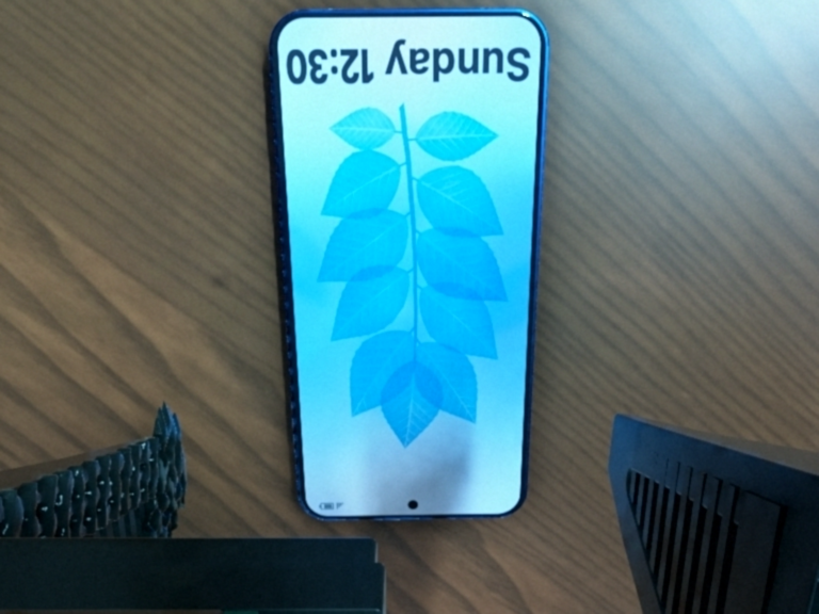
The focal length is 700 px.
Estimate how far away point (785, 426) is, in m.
0.232
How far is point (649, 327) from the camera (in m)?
0.222
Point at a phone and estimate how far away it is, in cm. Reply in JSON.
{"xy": [388, 349], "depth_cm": 21.6}
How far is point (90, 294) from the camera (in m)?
0.222
